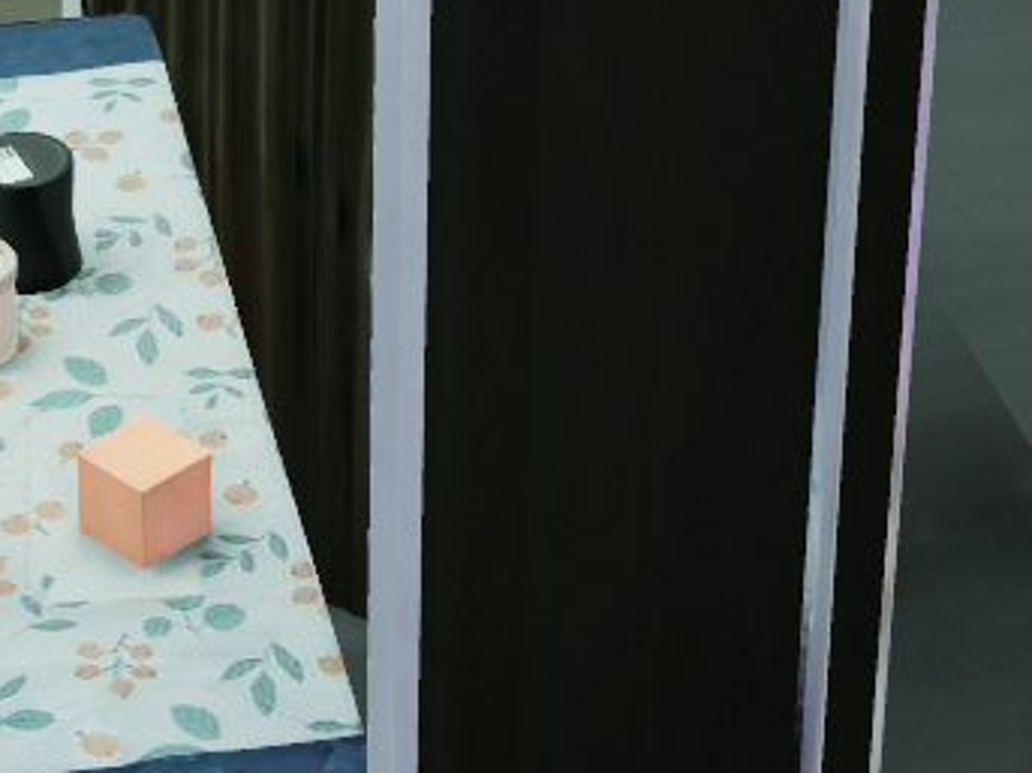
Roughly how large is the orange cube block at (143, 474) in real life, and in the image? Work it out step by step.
Physical size ≈ 11.1 cm
Opposite edges: (141, 418), (147, 568)
Apparent size = √((147 - 141)² + (568 - 418)²) = 150 px
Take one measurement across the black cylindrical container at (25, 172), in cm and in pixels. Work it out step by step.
Physical size ≈ 12.6 cm
Opposite edges: (16, 132), (31, 294)
Apparent size = √((31 - 16)² + (294 - 132)²) = 163 px
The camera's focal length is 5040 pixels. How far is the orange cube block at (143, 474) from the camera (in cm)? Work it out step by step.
Depth = focal length · physical size / apparent size = 5040 · 11.1 / 150 = 373.0 cm
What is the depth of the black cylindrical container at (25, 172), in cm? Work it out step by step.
Depth = focal length · physical size / apparent size = 5040 · 12.6 / 163 = 389.6 cm
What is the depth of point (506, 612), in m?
2.871
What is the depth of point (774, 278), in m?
3.022
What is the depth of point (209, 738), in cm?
341.4
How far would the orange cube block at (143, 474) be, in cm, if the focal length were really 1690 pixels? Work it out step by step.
Depth = focal length · physical size / apparent size = 1690 · 11.1 / 150 = 125.1 cm
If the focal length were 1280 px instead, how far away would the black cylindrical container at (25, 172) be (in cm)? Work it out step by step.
Depth = focal length · physical size / apparent size = 1280 · 12.6 / 163 = 98.9 cm
